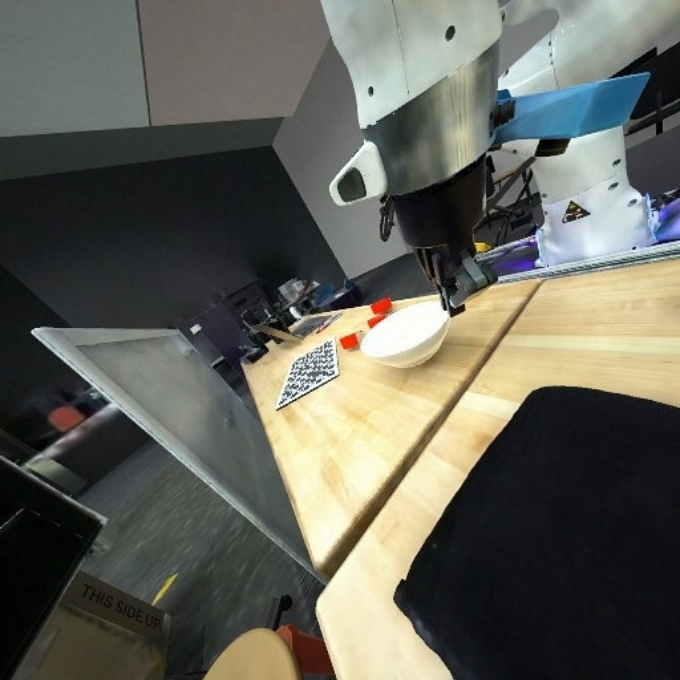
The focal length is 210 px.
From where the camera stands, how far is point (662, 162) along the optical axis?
0.667m

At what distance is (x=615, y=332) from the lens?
0.835 feet

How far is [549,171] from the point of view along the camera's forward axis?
401mm

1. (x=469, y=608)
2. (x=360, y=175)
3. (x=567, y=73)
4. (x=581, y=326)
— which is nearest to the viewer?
(x=469, y=608)

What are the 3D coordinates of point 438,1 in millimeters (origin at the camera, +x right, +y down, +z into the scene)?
(47, -160, 100)

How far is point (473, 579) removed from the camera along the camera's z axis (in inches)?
5.22

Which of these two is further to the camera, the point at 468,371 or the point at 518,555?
the point at 468,371

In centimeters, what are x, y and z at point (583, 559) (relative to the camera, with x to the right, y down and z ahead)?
(13.0, 11.7, 11.3)

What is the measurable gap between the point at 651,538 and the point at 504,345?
0.263m

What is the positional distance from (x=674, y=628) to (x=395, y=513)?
168 mm

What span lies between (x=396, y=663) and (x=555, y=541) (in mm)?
139

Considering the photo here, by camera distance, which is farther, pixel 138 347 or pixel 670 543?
pixel 138 347

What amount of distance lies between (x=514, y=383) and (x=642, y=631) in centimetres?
21.4

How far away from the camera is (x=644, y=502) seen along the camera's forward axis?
11.5 cm

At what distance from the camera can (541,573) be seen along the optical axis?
11.8cm

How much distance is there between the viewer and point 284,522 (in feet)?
2.226

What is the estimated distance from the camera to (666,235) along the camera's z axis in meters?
0.367
